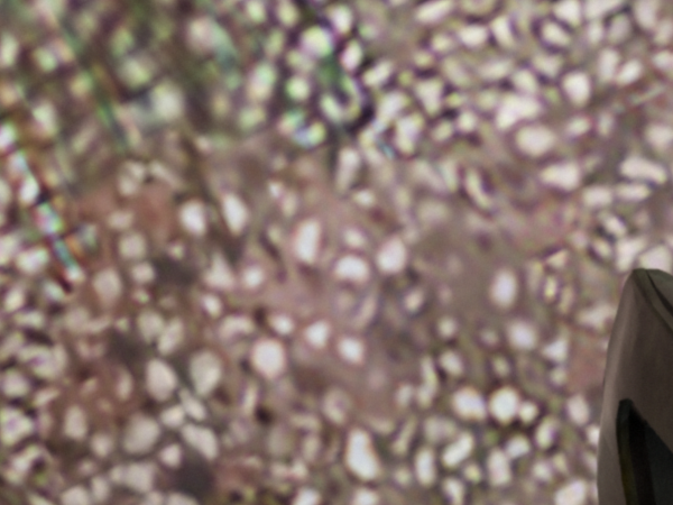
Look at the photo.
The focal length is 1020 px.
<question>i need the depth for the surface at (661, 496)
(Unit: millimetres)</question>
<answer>89</answer>
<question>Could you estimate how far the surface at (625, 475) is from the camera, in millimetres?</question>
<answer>90</answer>
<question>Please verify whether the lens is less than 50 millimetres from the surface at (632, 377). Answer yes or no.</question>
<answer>No.</answer>
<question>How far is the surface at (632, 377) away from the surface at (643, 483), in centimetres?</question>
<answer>1.0</answer>
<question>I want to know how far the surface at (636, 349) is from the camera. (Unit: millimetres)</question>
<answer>89</answer>
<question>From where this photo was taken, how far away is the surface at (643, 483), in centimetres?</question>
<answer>9.2</answer>
